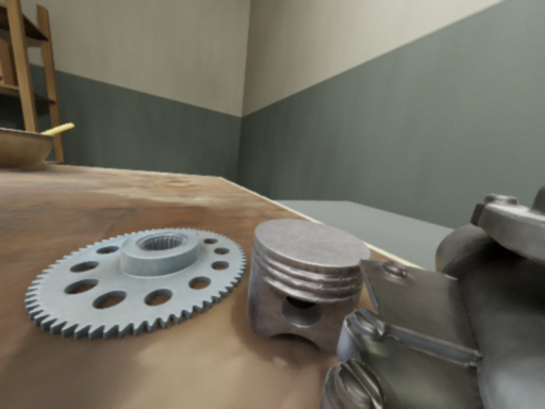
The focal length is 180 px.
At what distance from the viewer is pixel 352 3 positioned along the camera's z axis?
85.5cm

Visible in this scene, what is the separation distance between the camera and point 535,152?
43.5cm

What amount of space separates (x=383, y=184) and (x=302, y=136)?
2.015 ft

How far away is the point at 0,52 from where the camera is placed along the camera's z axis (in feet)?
3.40

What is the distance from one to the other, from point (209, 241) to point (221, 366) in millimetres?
101

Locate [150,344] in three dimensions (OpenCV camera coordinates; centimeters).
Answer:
(-4.5, 5.2, 6.7)

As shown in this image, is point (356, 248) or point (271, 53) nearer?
point (356, 248)

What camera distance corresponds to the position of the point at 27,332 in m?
0.07

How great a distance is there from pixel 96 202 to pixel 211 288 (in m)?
0.23

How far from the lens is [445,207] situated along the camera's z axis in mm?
575

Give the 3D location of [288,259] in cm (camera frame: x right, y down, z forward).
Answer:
(0.6, 1.9, 6.1)

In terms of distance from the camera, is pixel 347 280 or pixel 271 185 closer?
pixel 347 280

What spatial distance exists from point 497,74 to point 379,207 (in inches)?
18.72

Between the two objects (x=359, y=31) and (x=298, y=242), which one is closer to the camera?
(x=298, y=242)

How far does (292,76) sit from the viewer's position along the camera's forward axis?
1.26 meters

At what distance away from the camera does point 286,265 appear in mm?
64

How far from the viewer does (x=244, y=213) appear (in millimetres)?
254
